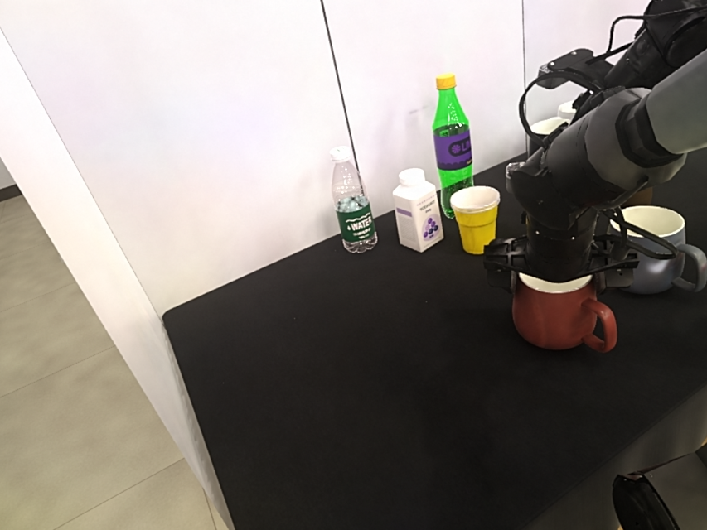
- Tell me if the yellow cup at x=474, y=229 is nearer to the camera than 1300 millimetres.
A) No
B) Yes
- B
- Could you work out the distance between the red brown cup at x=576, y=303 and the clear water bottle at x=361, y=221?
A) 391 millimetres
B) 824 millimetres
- A
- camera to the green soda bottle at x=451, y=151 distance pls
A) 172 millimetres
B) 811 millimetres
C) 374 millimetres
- B
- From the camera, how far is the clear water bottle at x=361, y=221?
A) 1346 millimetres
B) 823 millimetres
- B
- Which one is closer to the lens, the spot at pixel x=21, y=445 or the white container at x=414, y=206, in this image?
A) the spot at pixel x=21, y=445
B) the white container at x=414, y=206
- B
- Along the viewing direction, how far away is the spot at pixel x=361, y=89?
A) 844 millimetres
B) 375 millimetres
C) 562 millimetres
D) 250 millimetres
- A
